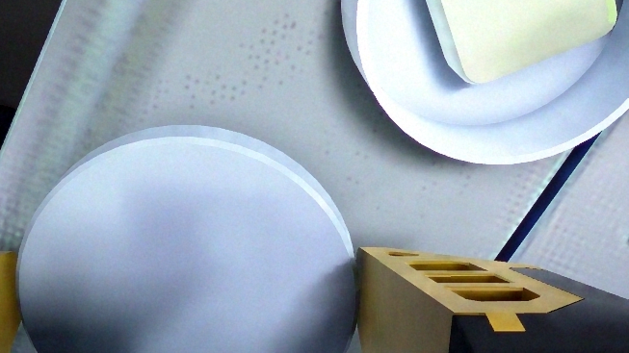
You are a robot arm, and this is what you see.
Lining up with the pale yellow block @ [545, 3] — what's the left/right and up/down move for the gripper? right by 7.1 cm and up by 5.5 cm
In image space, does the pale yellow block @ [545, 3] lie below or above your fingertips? above
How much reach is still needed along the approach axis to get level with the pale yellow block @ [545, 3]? 1.3 cm
